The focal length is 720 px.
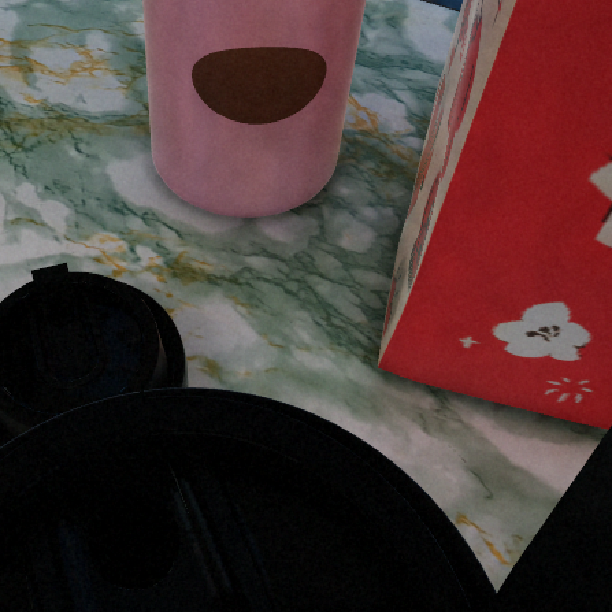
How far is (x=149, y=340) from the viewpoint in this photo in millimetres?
275

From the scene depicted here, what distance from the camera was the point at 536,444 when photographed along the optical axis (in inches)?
13.08

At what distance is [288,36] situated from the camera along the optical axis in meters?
0.31

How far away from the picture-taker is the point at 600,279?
0.27 metres

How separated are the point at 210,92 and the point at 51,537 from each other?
269 millimetres

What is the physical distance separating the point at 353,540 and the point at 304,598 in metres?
0.01

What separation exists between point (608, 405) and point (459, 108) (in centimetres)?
14.8

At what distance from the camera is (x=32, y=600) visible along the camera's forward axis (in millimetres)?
85

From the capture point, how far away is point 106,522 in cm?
9.6

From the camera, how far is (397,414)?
1.091ft

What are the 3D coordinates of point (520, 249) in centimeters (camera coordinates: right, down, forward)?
(7.2, -1.9, 26.2)

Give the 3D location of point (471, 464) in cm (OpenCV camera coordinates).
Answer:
(6.9, 6.8, 32.3)

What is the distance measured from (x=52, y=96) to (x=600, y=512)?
437 mm

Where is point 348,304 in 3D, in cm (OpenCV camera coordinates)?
(1.9, -0.1, 36.5)

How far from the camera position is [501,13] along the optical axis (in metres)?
0.21

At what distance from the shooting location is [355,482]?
3.70 inches
